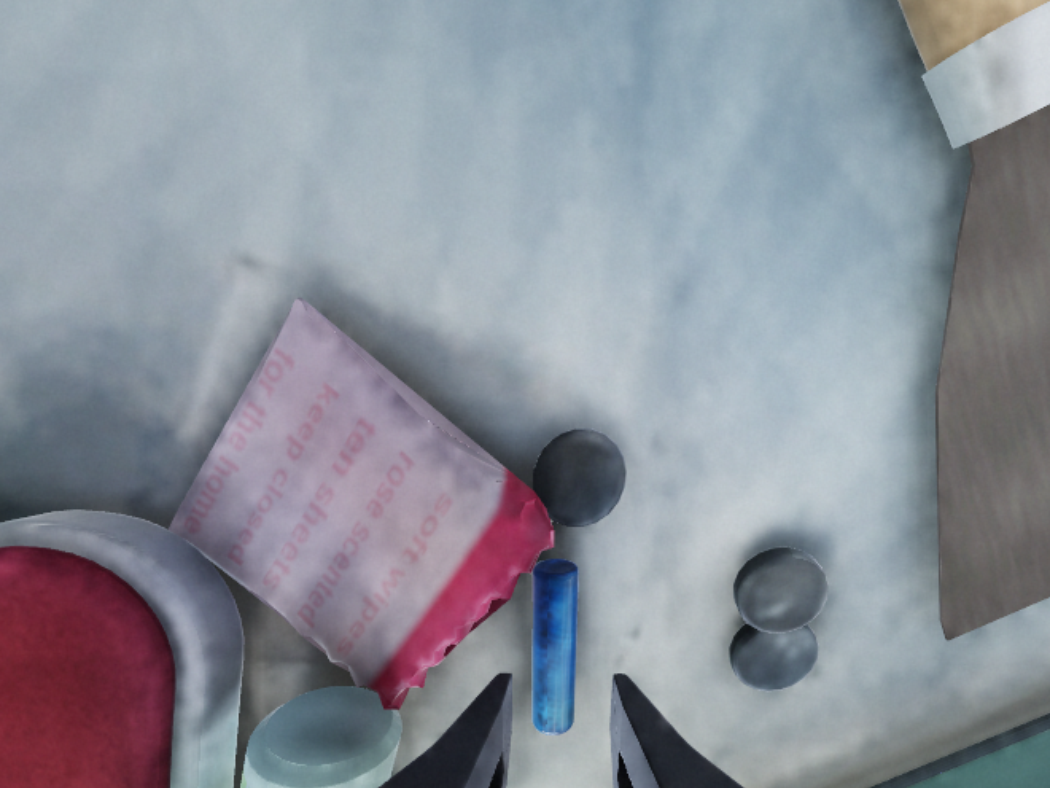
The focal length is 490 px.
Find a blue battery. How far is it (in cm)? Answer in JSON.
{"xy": [551, 667], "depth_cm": 11.1}
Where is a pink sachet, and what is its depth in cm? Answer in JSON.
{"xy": [352, 457], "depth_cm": 10.0}
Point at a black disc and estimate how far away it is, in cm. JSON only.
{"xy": [570, 468], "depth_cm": 10.5}
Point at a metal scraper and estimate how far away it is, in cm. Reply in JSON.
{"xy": [1033, 495], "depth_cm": 10.8}
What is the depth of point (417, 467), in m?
0.10
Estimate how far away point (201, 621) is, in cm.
9.8
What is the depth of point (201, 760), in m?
0.10
